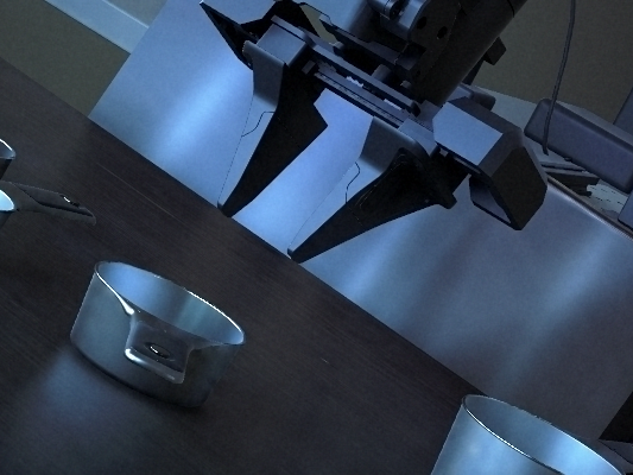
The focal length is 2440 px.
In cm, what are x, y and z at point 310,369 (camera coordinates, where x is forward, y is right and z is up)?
(122.5, -0.3, -6.6)

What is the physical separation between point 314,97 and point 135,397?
20.1 centimetres

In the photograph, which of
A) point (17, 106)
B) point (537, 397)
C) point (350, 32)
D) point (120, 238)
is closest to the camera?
point (350, 32)

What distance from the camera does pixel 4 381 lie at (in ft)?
3.150

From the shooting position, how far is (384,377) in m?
1.290

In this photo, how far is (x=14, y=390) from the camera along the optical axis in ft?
3.139

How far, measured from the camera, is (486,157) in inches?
41.81

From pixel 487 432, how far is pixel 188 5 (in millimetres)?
578

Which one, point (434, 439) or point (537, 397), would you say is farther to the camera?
point (537, 397)

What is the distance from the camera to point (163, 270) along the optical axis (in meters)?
1.272

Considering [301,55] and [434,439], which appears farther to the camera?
[434,439]

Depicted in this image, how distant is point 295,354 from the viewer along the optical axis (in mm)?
1240

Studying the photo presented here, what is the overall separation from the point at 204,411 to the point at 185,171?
0.521 m

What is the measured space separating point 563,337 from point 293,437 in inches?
13.84

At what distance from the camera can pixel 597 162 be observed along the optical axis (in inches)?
87.40

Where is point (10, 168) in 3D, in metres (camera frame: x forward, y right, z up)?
(1.321, -0.166, 0.038)

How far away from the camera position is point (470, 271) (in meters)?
1.474
